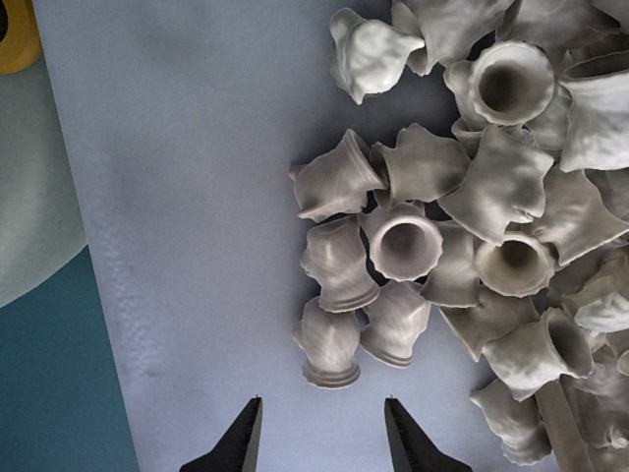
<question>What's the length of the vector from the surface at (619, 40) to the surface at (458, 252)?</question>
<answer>around 0.081m</answer>
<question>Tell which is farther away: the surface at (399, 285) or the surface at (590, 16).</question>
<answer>the surface at (399, 285)</answer>
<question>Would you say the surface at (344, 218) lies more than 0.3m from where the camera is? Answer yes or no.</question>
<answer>no</answer>
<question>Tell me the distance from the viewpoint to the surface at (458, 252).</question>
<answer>around 0.157m</answer>
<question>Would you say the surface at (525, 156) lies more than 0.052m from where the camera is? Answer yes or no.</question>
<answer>yes</answer>
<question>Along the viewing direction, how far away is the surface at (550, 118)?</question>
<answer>around 0.139m</answer>
